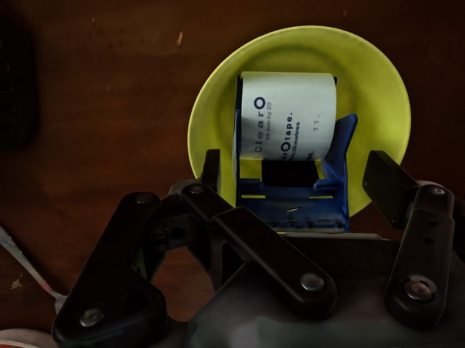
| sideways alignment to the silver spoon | left: 21.3 centimetres |
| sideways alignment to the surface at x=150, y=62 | left: 8.0 centimetres |
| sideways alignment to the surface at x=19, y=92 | left: 16.2 centimetres |
